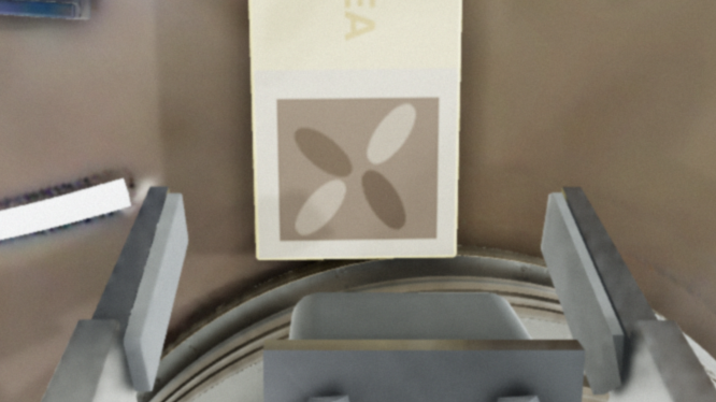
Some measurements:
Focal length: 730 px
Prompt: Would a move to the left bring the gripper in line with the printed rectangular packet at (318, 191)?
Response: Yes.

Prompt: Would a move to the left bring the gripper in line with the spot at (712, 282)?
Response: No.

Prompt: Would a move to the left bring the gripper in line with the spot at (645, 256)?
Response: No.

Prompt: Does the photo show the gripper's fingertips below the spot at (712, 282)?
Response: No.

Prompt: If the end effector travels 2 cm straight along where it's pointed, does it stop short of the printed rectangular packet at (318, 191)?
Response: Yes.

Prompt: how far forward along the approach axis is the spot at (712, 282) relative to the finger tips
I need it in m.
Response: The remaining forward travel before the fingers are even with the spot at (712, 282) is 0.043 m.

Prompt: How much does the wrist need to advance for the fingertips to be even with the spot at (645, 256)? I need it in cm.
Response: The forward offset of the spot at (645, 256) from the gripper's fingertips along the gripper's axis is 4.6 cm.

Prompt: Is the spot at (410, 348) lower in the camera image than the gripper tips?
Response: Yes.

